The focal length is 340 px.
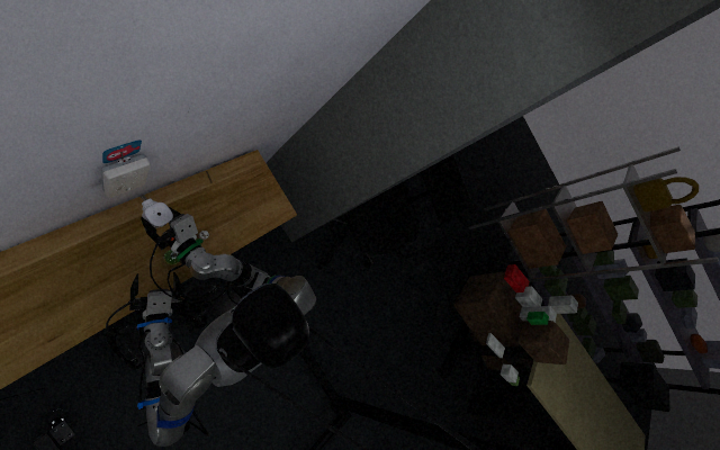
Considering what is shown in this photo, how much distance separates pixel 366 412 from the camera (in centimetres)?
157.9

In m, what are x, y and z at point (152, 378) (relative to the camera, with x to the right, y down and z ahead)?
(-0.465, 0.344, 0.759)

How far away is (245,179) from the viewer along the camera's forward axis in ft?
4.114

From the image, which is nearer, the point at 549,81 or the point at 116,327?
the point at 549,81

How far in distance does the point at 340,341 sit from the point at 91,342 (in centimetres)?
121.5

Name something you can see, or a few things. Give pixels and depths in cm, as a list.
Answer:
- white mosquito repellent heater (151, 206): 81.7 cm
- white power strip (134, 177): 77.8 cm

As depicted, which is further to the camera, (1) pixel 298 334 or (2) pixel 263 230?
(2) pixel 263 230

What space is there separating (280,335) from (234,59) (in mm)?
489

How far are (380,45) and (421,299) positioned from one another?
1932 millimetres

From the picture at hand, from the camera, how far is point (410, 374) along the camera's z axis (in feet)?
7.600

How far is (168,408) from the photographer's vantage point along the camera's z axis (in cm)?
66.4

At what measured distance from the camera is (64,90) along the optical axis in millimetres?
437

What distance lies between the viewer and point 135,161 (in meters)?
0.734

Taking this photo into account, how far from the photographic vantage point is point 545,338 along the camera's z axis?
1.766 m

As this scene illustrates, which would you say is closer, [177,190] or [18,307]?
[18,307]

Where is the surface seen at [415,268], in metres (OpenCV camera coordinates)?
(0.425, 0.331, 2.584)

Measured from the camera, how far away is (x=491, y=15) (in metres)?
0.804

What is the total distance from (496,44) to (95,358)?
183.1cm
